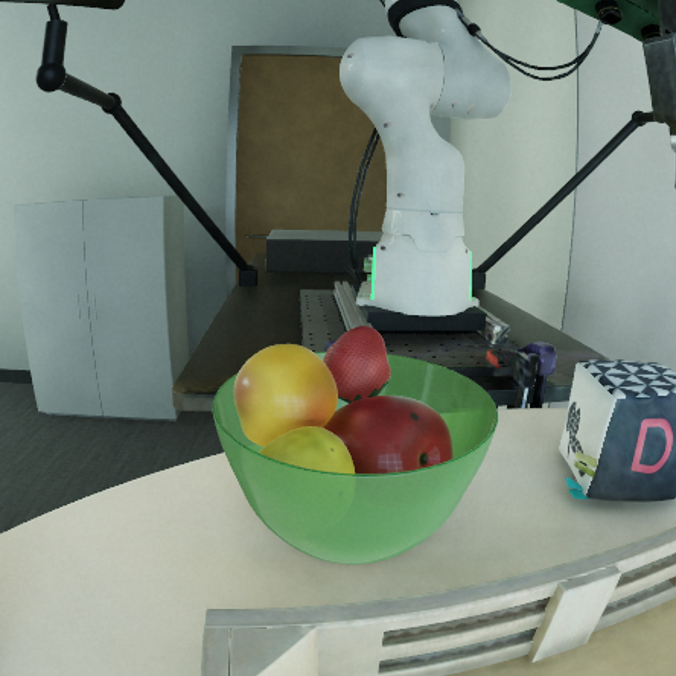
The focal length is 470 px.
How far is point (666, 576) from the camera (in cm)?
17.2
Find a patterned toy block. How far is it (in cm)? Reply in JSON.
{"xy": [615, 407], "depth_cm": 26.1}
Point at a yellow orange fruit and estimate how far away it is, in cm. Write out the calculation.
Pixel: (276, 376)
Endpoints: (236, 406), (331, 375)
Apparent size = √((331 − 236)² + (406 − 375)²) = 100 px
Real size ≈ 5.6 cm
Distance = focal length × real size ÷ apparent size = 470 × 5.6 ÷ 100 = 26.3 cm
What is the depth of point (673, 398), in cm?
25.5
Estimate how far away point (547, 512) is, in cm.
27.8
